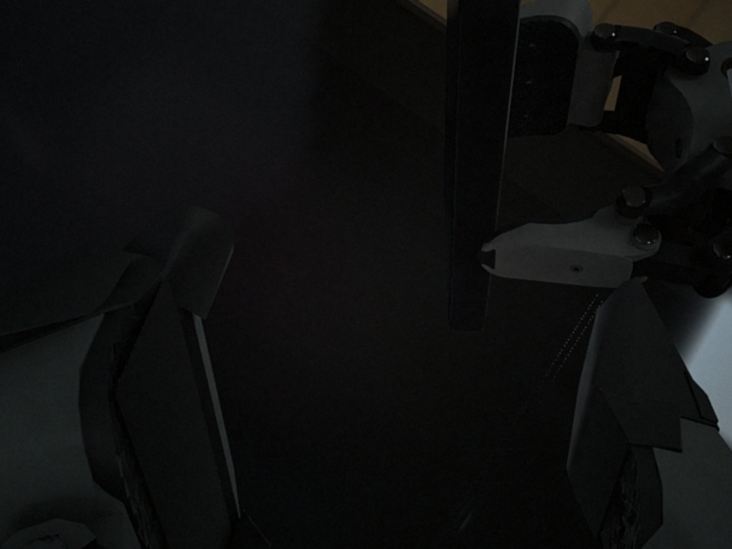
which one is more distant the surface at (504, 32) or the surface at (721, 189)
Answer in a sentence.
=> When the surface at (504, 32) and the surface at (721, 189) are compared by camera distance, the farther is the surface at (721, 189).
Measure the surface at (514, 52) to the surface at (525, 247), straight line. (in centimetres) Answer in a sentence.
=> The vector from the surface at (514, 52) to the surface at (525, 247) has a length of 7.6 centimetres.
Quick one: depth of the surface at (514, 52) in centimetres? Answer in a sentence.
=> The camera depth at the surface at (514, 52) is 18.9 centimetres.
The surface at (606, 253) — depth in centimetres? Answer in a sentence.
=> The distance from the camera to the surface at (606, 253) is 24.2 centimetres.
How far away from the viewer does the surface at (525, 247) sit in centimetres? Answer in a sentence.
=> In this image, the depth of the surface at (525, 247) is roughly 24.8 centimetres.
